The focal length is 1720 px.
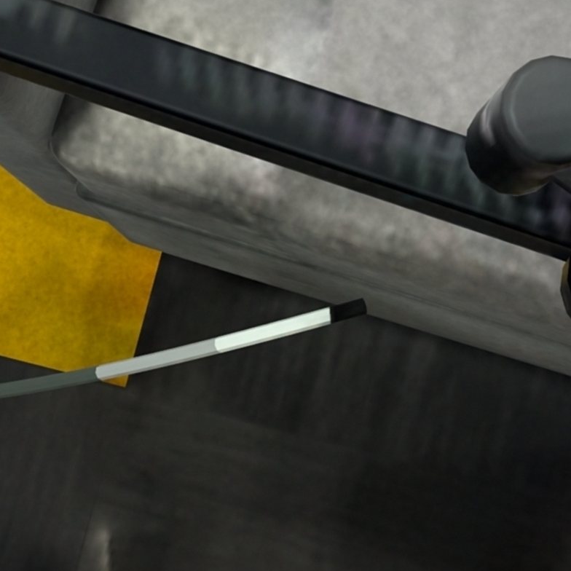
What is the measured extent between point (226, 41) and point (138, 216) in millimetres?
151

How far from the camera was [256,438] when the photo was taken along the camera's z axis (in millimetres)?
1363

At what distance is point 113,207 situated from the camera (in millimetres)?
1068

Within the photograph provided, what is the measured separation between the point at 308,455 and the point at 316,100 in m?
0.93

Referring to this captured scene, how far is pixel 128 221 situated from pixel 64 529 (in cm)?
35.6

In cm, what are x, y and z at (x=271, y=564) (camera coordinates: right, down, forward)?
(-1.1, 21.9, 134.7)

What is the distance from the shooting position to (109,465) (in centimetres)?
137.2

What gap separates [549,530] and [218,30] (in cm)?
54.7

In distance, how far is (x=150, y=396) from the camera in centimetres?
137.7

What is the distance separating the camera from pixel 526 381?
1347 millimetres

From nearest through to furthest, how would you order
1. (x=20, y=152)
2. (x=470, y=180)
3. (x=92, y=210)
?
(x=470, y=180) < (x=20, y=152) < (x=92, y=210)

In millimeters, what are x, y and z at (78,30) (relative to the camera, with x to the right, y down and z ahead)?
(-54, -67, 451)

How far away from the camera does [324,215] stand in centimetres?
95.2

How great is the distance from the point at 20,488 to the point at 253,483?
0.619 ft

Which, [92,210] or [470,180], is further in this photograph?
[92,210]

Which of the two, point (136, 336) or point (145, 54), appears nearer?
point (145, 54)

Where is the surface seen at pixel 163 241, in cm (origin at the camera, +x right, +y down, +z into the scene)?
(-8.2, -3.0, 115.8)

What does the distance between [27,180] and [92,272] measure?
0.25 metres

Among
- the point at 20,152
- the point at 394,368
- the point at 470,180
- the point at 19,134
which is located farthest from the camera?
the point at 394,368

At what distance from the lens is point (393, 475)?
4.420 ft

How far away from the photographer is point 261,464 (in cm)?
135.9

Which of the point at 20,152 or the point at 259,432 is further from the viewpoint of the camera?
the point at 259,432

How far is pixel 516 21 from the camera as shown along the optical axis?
0.94 metres
